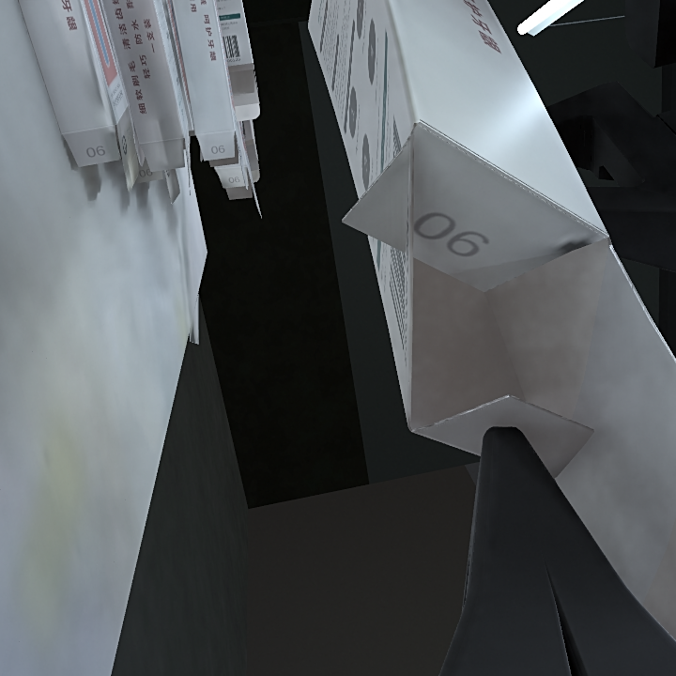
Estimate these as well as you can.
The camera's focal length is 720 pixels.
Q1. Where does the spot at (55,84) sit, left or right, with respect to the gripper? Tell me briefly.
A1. Looks like left.

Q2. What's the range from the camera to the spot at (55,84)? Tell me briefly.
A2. 36.7 centimeters.

